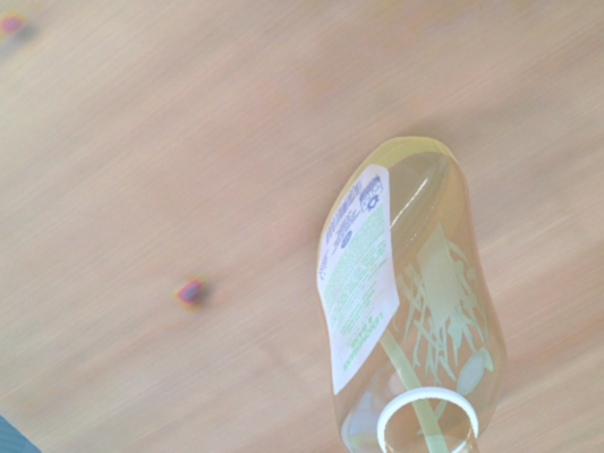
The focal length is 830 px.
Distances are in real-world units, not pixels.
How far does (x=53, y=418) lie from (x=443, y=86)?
22.0 centimetres

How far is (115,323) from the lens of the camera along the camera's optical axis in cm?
34.4

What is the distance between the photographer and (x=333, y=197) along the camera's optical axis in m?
0.319

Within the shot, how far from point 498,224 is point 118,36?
0.159 meters

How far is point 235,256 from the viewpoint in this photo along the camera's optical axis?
0.330 meters

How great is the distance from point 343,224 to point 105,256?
0.334ft

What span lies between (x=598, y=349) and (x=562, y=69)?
0.126 metres

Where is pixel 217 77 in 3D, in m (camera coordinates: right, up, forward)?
(-0.031, 0.054, 0.298)

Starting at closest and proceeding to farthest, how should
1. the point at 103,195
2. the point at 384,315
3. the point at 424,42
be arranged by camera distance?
the point at 384,315 → the point at 424,42 → the point at 103,195

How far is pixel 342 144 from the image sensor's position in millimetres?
309

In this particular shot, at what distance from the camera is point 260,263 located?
1.088ft

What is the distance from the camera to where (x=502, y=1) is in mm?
286

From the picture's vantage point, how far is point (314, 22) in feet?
0.950

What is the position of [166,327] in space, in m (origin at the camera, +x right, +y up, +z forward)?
(-0.056, -0.042, 0.345)

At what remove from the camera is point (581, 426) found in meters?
0.369

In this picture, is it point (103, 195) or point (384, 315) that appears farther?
point (103, 195)

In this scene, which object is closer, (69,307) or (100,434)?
(69,307)
